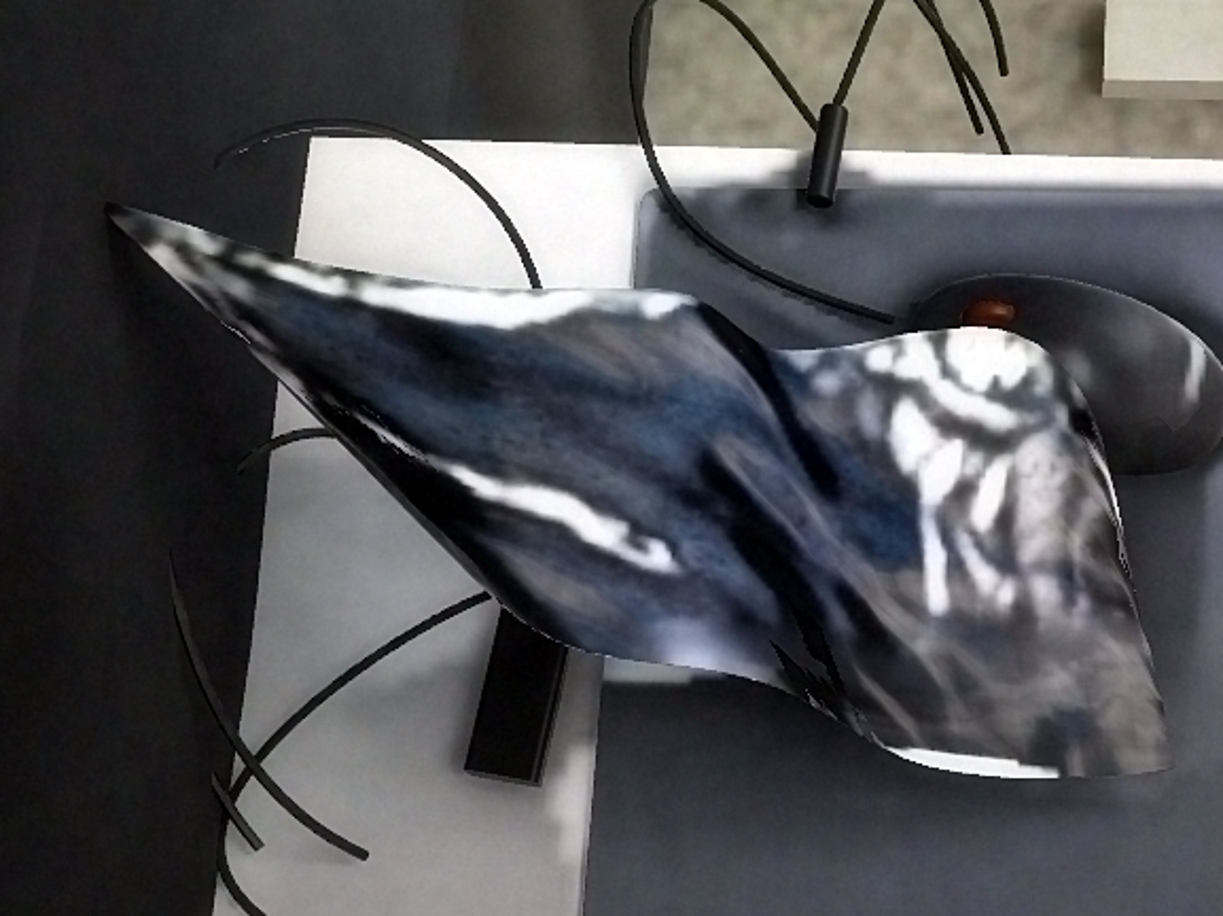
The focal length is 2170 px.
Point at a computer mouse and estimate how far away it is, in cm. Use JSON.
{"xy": [1181, 406], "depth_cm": 71.6}
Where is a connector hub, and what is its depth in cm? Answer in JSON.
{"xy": [524, 728], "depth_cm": 72.5}
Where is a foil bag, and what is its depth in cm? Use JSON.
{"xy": [664, 537], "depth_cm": 65.3}
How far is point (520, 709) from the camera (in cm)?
72.7
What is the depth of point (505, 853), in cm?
72.8
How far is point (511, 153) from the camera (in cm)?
79.2
